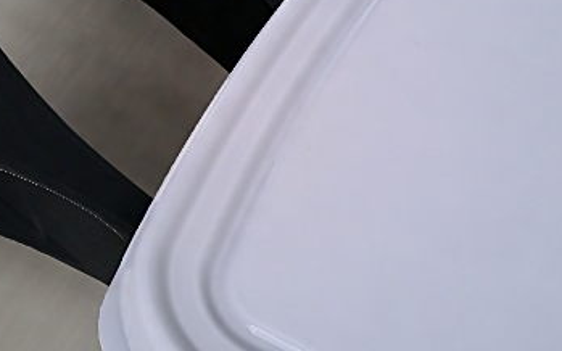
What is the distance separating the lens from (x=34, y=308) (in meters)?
0.244

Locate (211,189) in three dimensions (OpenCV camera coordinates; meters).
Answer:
(-0.011, 0.002, 0.189)

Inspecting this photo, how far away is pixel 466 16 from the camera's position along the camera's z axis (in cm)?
21.7

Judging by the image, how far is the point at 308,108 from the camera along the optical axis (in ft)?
0.661

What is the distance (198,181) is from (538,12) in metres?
0.076

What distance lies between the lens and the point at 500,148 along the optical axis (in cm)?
19.7

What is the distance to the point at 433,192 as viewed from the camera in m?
0.191

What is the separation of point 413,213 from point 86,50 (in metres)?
0.130

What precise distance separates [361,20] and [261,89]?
0.087ft

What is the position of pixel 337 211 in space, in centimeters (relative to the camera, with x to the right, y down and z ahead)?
(0.9, 0.6, 18.8)

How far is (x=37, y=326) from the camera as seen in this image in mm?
242

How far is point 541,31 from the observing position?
0.215 meters

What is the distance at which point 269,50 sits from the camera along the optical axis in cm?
20.7

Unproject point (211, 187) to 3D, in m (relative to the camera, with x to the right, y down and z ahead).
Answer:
(-0.011, 0.002, 0.190)

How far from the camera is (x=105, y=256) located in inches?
8.48
